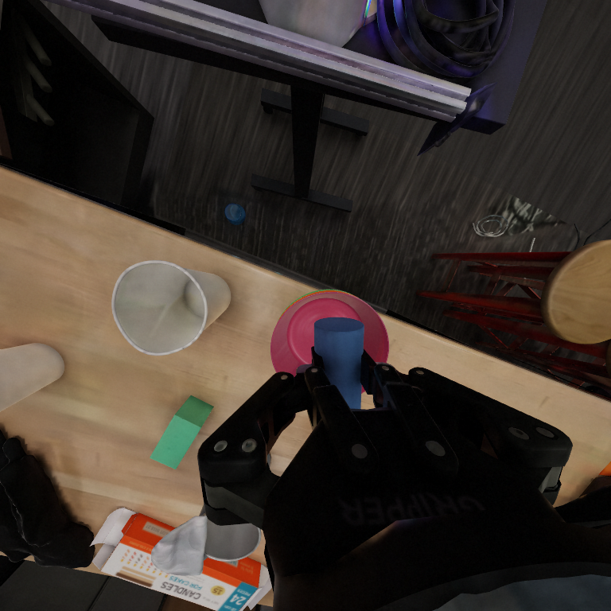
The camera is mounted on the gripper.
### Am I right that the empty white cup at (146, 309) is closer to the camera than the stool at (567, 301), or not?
yes

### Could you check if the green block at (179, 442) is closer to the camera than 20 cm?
no

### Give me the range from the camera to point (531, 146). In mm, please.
1130 mm

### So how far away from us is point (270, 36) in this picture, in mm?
248 mm

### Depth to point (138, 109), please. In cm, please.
97.0 cm

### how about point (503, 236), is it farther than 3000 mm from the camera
no

